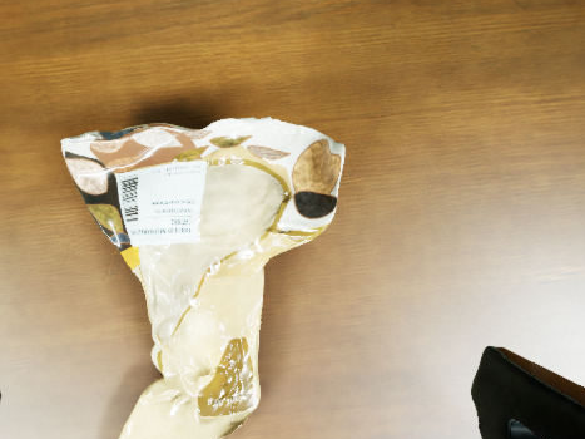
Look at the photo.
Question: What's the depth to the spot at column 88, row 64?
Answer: approx. 24.3 cm

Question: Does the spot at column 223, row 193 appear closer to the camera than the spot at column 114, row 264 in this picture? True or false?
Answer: true

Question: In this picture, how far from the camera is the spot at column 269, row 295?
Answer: approx. 24.9 cm

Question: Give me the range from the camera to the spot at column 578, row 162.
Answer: approx. 27.0 cm

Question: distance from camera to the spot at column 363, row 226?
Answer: approx. 25.6 cm

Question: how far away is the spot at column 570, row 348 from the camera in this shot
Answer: approx. 26.6 cm

